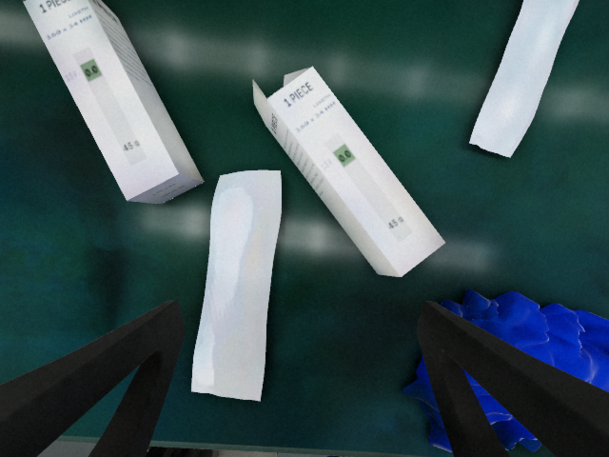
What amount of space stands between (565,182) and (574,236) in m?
0.049

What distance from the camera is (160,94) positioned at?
24.0 centimetres

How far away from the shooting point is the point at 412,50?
24.6 centimetres

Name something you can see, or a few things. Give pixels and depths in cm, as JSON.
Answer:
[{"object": "white carton", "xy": [96, 69], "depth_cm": 19.8}, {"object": "white packet", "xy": [240, 210], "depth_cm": 21.4}]

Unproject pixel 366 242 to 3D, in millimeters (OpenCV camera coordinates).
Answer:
(48, 11, 213)

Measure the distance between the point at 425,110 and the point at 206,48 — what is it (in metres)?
0.202

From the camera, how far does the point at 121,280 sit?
0.774ft

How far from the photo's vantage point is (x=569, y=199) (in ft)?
0.809

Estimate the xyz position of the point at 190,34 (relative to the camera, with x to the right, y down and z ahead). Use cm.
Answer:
(-10.0, -17.0, 24.2)

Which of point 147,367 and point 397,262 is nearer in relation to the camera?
point 147,367

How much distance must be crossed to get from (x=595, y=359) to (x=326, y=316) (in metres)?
0.221

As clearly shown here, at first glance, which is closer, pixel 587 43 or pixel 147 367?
pixel 147 367

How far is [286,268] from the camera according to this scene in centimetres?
23.9

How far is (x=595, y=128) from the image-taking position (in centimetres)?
24.9

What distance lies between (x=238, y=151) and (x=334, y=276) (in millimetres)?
137

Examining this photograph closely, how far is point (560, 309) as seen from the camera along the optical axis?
229 millimetres

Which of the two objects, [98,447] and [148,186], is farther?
[148,186]

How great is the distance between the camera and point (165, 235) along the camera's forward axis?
0.779 ft
